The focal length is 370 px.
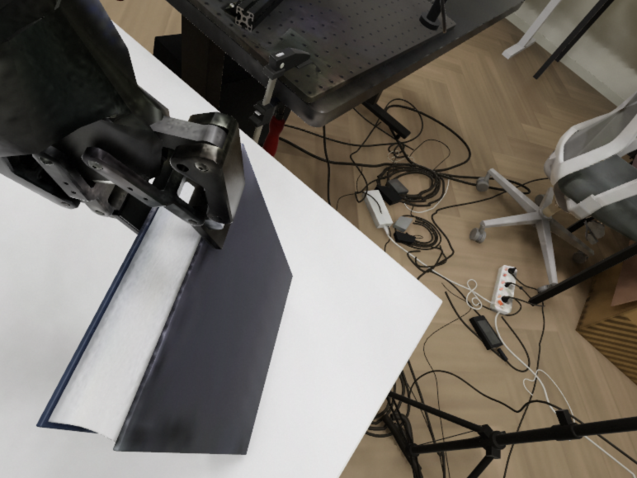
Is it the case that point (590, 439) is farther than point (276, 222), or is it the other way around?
point (590, 439)

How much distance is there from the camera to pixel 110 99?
0.14m

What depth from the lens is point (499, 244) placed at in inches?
69.51

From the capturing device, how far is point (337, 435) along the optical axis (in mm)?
436

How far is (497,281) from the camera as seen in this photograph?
1613 mm

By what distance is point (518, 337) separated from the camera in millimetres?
1506

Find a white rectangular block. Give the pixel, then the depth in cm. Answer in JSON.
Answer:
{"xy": [375, 210], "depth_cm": 158.8}

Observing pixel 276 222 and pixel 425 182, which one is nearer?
pixel 276 222

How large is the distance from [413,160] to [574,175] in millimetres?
720

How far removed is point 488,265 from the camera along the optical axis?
167.1cm

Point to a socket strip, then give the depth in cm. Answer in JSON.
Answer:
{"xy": [496, 306], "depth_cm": 151.1}

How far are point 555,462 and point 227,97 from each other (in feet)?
5.39

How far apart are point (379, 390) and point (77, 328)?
0.36m

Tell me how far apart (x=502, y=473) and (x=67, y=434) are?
4.354 feet

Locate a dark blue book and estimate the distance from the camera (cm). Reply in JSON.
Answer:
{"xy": [148, 332], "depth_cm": 21.8}

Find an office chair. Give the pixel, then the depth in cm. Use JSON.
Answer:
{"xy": [593, 162], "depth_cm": 127.9}

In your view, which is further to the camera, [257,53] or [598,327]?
[598,327]

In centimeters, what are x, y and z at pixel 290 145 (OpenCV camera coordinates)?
(-11.9, -42.0, 169.0)

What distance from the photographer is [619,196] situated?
124.2 centimetres

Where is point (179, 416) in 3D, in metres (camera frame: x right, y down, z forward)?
(-0.088, 0.113, 0.241)

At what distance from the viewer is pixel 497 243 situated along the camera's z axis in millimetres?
1765
